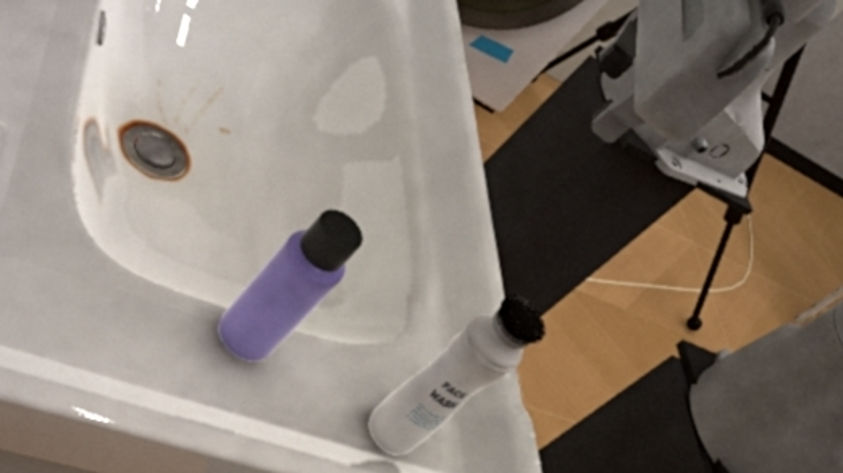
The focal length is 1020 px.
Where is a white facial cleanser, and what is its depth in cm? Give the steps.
Pixel: (433, 401)
Endpoints: (424, 368), (460, 407)
Size in pixels = √((460 - 424)² + (407 - 368)²) = 53 px
True size ≈ 3.4 cm
Depth = focal length · true size / size in pixels = 1020 · 3.4 / 53 = 65.4 cm
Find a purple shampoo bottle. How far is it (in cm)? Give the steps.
Pixel: (301, 289)
Endpoints: (254, 277), (301, 321)
Size in pixels = √((301 - 254)² + (321 - 277)²) = 64 px
True size ≈ 4.0 cm
Depth = focal length · true size / size in pixels = 1020 · 4.0 / 64 = 63.8 cm
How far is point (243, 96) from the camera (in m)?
1.013
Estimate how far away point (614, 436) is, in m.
0.933
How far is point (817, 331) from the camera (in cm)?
80.9
